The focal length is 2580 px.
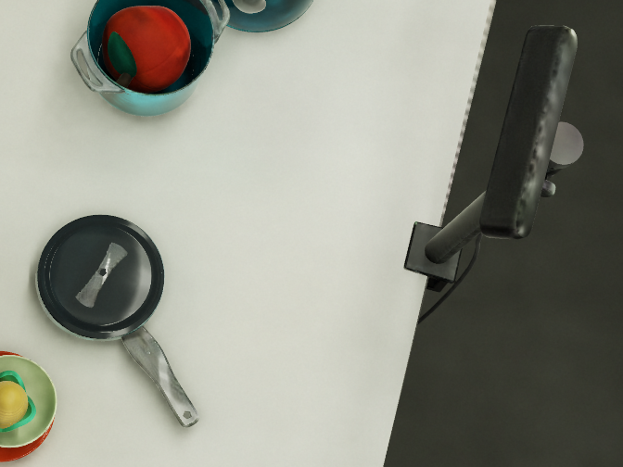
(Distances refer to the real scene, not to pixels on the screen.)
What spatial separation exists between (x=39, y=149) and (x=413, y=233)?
13.77 inches

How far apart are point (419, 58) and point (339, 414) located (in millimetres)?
349

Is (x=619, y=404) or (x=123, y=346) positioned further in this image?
(x=619, y=404)

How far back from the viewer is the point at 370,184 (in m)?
2.376

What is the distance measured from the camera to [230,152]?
2366 mm

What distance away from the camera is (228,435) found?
7.544ft

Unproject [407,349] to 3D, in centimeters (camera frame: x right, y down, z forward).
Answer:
(8.7, 10.6, 234.2)

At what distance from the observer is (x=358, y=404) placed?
232.3 cm

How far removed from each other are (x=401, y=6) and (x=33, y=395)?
509 millimetres

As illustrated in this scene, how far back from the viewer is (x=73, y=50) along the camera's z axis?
2.283 metres

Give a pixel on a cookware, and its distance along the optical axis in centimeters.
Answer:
[81, 271], 228.1 centimeters

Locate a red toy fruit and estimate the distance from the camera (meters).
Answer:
[147,39], 2.296 meters

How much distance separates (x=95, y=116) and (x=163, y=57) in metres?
0.098

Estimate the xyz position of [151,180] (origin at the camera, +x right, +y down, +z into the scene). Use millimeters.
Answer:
(-146, -49, 2349)

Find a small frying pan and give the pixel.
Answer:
(161,372)

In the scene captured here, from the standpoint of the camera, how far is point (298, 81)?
2392mm

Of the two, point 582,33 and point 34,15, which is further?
point 582,33

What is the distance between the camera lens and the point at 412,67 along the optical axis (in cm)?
241.1

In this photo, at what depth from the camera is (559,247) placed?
319.4 cm
